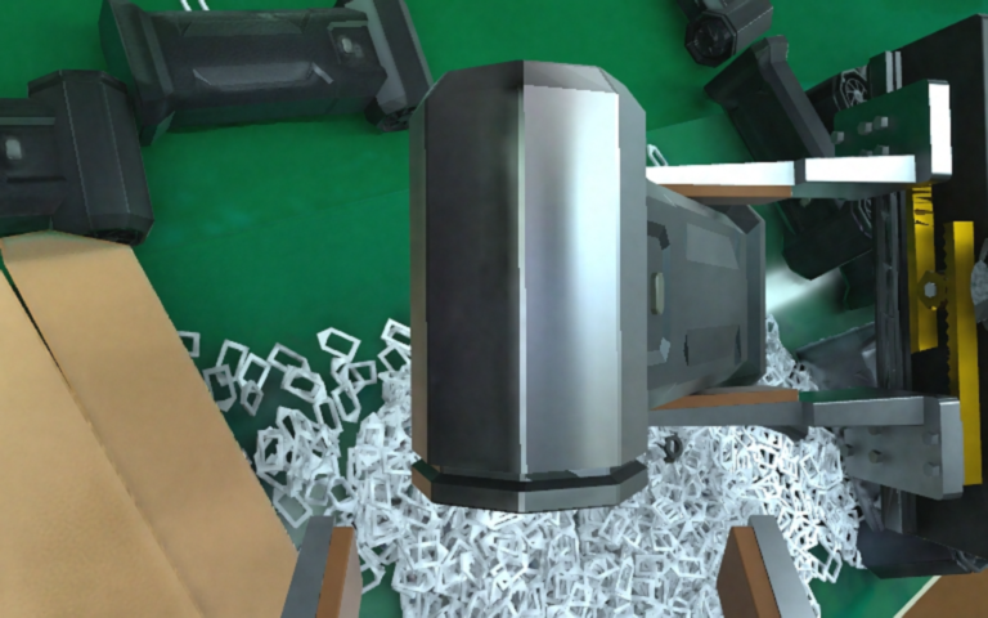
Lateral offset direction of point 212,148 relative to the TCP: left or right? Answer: I'm going with left.
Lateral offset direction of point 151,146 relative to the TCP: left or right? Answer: I'm going with left.
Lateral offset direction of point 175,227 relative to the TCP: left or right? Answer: I'm going with left.
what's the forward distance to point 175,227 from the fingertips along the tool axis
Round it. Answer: 25 cm.
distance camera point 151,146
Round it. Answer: Approximately 38 cm.
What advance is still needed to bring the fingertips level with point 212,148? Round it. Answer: About 29 cm along the axis.
